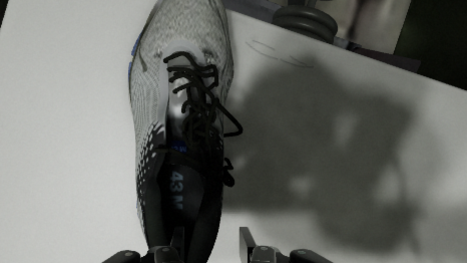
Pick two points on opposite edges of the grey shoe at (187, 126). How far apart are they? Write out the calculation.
Actual size ≈ 9.7 cm
Opposite edges: (135, 131), (240, 123)
Size in the image = sqrt((240 - 135)^2 + (131 - 123)^2) = 105 px
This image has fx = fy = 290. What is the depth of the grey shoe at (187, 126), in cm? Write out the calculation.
Distance from the camera = focal length * actual size / size in the image = 290 * 9.7 / 105 = 26.8 cm
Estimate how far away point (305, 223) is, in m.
0.343
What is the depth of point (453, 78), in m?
1.234
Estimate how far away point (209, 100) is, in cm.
25.0
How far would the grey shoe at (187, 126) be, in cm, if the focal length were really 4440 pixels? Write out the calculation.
Distance from the camera = focal length * actual size / size in the image = 4440 * 9.7 / 105 = 410.2 cm
